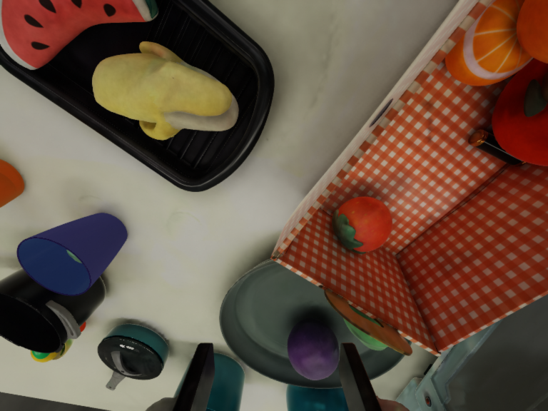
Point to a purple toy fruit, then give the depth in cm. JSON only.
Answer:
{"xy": [305, 356], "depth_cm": 28.9}

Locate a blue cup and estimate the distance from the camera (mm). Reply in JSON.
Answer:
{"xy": [93, 234], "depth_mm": 260}

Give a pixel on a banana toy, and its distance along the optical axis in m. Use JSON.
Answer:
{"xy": [191, 90], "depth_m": 0.166}

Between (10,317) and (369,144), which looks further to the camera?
(10,317)

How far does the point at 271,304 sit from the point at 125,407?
523mm

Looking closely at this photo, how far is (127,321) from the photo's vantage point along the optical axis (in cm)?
40.1

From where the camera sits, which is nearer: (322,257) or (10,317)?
(322,257)

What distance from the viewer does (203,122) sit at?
0.615 ft

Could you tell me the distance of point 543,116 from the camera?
0.517 ft

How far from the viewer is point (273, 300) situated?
332mm

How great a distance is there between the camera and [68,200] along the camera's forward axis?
303 mm

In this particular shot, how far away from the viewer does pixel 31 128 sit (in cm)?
26.5

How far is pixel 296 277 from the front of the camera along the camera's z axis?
0.309 metres

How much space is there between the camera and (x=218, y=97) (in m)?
0.167

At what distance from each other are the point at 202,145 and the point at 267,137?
0.071 meters

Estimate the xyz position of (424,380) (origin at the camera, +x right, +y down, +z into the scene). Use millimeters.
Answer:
(215, 251, 334)

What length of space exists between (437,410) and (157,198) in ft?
1.470

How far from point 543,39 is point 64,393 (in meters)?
0.932

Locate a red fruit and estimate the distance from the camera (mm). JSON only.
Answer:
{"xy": [375, 220], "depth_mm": 208}

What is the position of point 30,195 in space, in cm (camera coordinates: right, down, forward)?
(-32.0, -1.3, 30.6)
